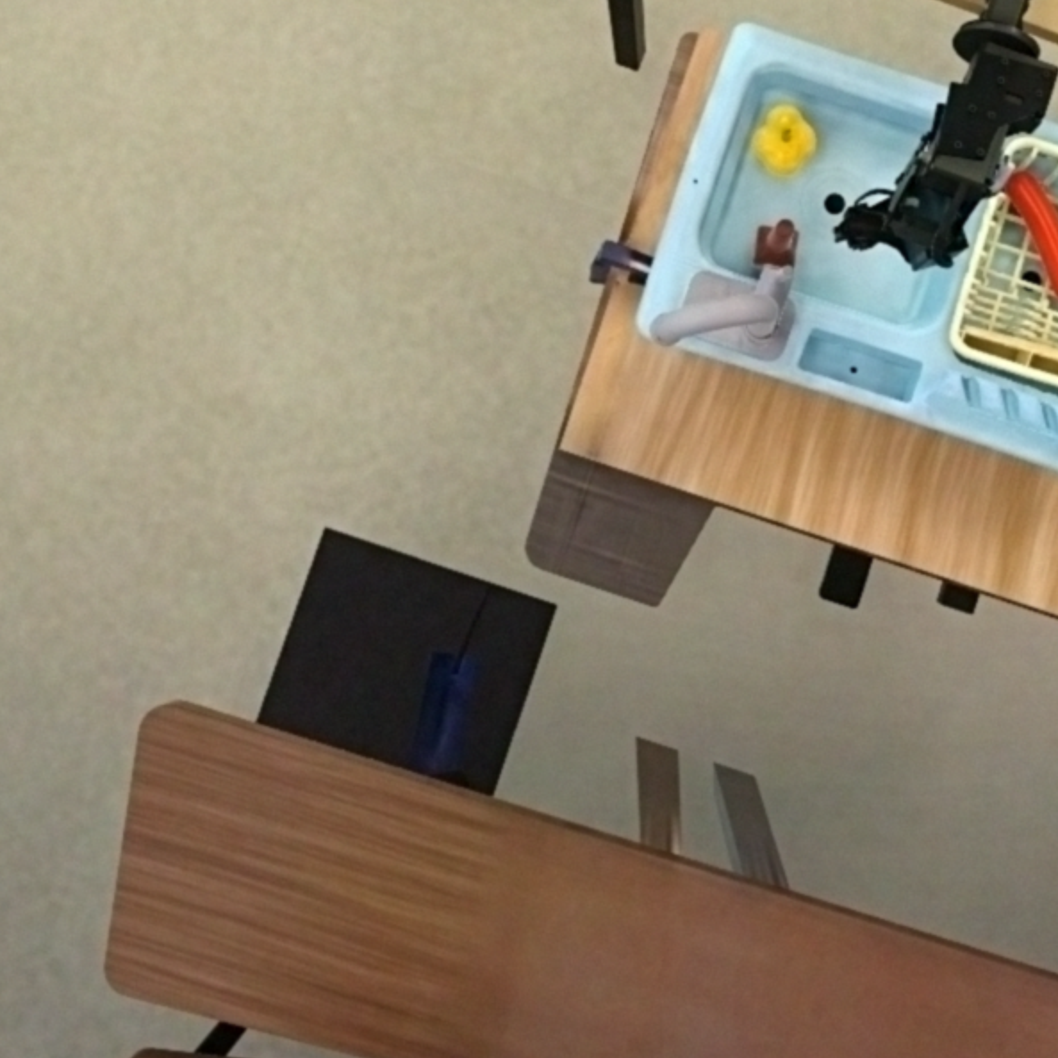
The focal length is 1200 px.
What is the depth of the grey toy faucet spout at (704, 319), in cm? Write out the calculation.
Real span ≈ 8.6 cm
Opposite edges: (651, 322), (777, 317)
Span in pixels = √((777 - 651)² + (322 - 317)²) = 126 px
Distance = focal length · real span / span in pixels = 1200 · 8.6 / 126 = 81.9 cm
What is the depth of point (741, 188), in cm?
102.1
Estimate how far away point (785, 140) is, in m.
0.96
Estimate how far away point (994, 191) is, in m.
0.71
